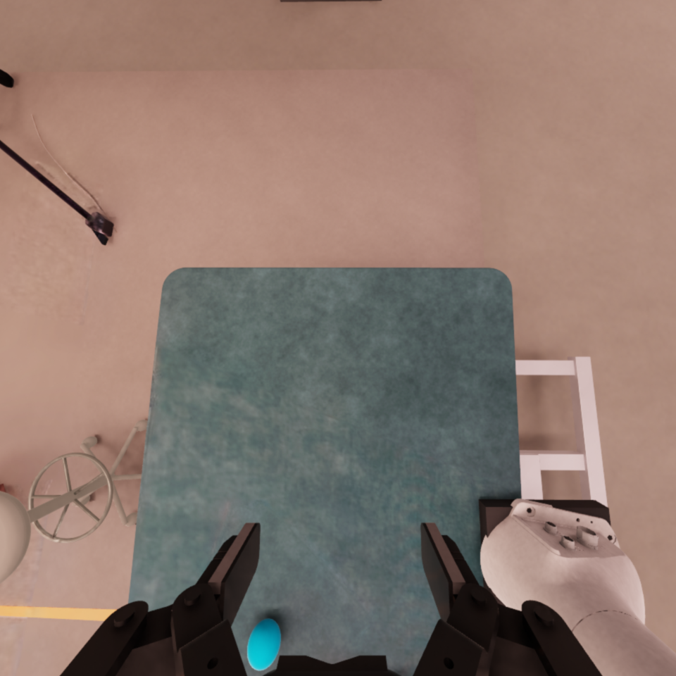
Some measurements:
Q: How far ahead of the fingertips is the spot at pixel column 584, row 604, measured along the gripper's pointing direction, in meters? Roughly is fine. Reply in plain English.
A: The remaining forward travel before the fingers are even with the spot at pixel column 584, row 604 is 0.16m.
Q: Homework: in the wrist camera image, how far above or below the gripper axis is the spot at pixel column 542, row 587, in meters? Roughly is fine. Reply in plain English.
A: The gripper's vertical error to the spot at pixel column 542, row 587, expressed in its own frame, is 0.19m down.
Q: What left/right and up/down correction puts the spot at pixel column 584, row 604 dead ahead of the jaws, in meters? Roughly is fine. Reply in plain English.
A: In its own frame, the gripper should go toward the spot at pixel column 584, row 604 by 0.27m right and 0.18m down.
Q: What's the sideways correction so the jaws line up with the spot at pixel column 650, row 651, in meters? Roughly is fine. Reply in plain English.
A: Measured left/right from the fingertips, the spot at pixel column 650, row 651 sits 0.29m right.
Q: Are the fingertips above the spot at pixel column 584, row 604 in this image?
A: Yes.
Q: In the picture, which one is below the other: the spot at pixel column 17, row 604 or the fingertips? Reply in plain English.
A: In the picture, the spot at pixel column 17, row 604 is below the fingertips.
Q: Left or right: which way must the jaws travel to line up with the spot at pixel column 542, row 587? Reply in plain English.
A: With the gripper as reference, the spot at pixel column 542, row 587 sits to the right.
